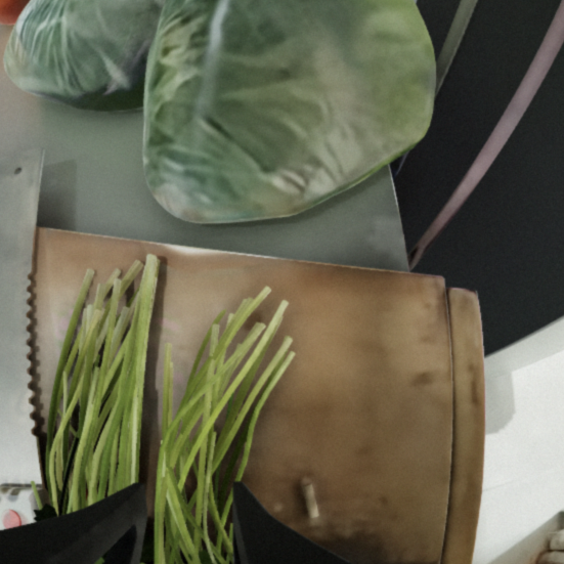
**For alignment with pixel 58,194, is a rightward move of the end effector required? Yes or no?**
No.

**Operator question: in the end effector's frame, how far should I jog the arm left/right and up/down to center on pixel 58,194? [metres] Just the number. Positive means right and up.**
(-0.104, 0.113)

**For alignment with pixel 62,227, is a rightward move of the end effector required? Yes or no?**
No.

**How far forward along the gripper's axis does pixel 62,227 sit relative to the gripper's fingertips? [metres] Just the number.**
0.124

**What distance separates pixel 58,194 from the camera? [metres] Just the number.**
0.235

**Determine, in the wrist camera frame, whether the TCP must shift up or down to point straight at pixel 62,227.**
up

